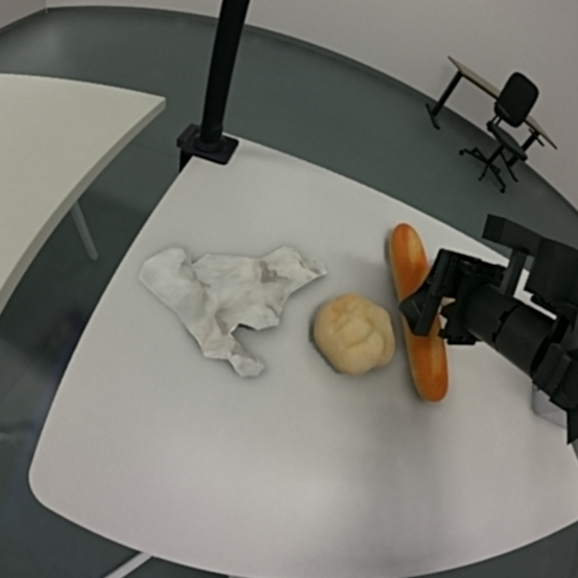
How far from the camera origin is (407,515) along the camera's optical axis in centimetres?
28.0

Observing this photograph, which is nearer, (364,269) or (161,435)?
(161,435)

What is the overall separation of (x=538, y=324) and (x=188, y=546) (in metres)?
0.378

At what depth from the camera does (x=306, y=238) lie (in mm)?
424

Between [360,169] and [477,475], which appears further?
[360,169]

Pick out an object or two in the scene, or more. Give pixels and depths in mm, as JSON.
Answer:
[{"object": "light yellow bread roll", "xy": [351, 350], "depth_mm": 323}, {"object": "white crumpled scrap", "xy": [235, 296], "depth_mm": 336}]

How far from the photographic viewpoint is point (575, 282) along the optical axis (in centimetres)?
16.9

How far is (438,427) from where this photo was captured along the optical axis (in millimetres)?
346

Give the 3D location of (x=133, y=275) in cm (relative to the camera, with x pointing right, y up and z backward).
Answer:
(-18.1, 1.3, -32.3)

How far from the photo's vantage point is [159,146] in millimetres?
1438

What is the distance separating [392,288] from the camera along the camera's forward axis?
16.88 inches

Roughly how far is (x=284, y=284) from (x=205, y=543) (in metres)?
0.302

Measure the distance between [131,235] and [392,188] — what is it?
1.576 m

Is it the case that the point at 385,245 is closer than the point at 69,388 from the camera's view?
No

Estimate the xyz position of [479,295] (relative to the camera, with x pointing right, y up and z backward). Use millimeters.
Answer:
(197, -10, -274)

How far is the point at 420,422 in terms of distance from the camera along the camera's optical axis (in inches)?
13.51

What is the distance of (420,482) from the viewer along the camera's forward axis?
304 mm

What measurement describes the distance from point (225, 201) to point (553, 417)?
0.689 metres
